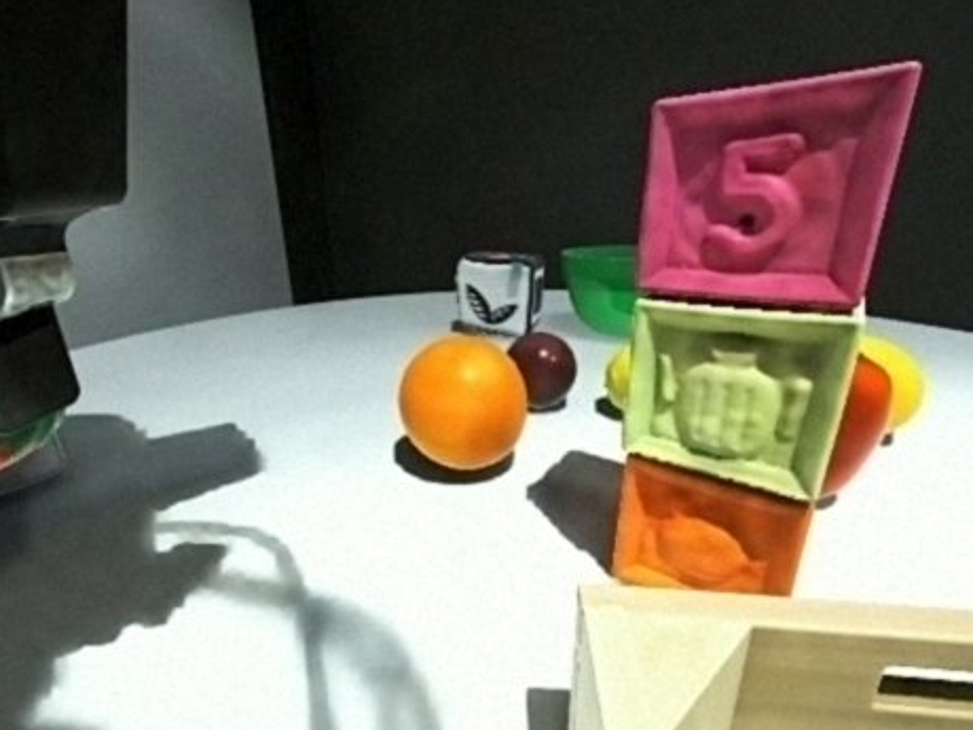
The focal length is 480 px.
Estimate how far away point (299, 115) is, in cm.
97.9
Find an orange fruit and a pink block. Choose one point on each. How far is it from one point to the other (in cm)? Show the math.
Orange fruit: at (443, 409), depth ≈ 22.2 cm
Pink block: at (764, 191), depth ≈ 12.0 cm
Gap in the image plane ≈ 10.3 cm
Depth gap = 22.2 - 12.0 = 10.2 cm
Straight-line distance = √(gap in the image plane² + depth gap²) = √(10.3² + 10.2²) = 14.5 cm
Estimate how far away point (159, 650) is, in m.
0.157
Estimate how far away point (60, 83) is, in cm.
8.2
